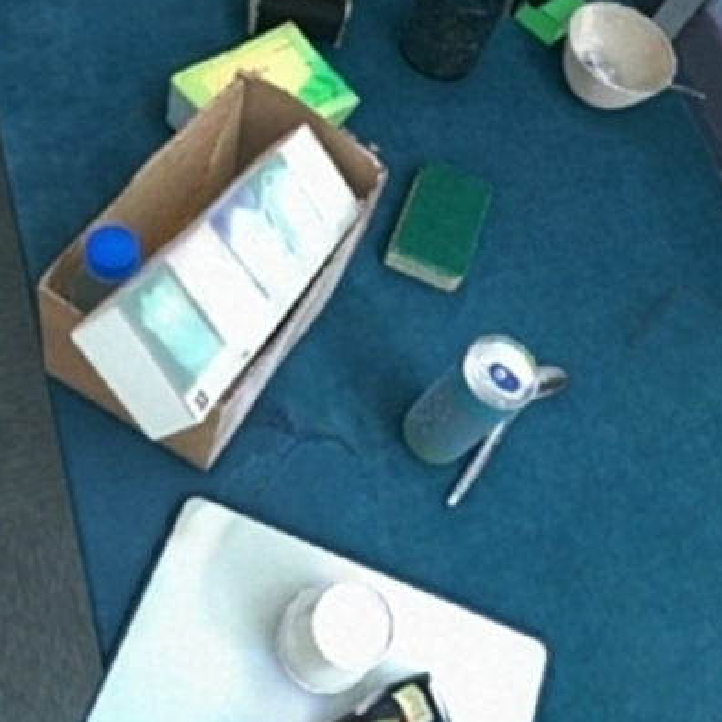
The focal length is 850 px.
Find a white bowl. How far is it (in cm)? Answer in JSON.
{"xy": [653, 57], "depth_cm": 88.6}
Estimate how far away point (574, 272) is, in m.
0.795
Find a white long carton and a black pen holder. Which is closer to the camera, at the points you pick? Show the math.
White long carton: at (199, 322), depth ≈ 46.2 cm
Black pen holder: at (421, 35), depth ≈ 81.6 cm
Depths: 46.2 < 81.6
Closer: white long carton
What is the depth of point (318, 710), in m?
0.581
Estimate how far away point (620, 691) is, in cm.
64.4
